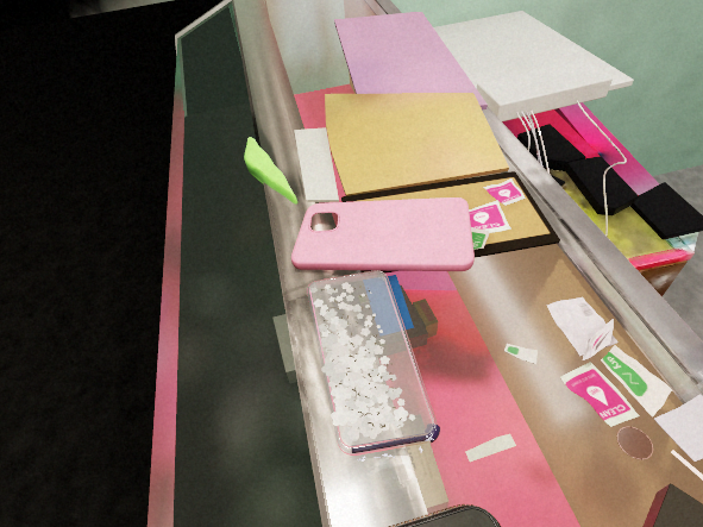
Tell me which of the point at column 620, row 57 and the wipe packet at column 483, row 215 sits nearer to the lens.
wipe packet at column 483, row 215
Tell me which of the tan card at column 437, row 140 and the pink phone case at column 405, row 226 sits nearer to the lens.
pink phone case
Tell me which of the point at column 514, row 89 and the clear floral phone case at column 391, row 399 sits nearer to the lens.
clear floral phone case at column 391, row 399
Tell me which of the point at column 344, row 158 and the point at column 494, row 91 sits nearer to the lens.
point at column 344, row 158
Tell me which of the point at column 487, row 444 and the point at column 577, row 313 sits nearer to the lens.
point at column 487, row 444
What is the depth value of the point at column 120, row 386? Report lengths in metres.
1.528
